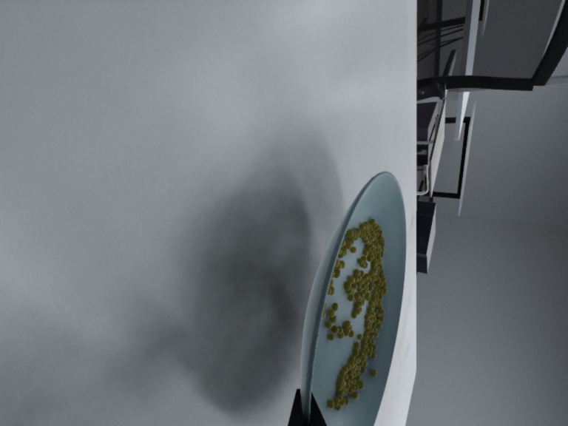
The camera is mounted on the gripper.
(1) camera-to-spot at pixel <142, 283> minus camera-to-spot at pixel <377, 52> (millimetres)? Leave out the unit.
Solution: -190
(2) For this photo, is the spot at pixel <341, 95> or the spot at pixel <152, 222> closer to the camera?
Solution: spot at pixel <152, 222>
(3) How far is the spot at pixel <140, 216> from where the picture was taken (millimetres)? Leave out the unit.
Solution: 103
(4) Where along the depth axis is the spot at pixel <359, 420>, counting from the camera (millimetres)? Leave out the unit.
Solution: 203
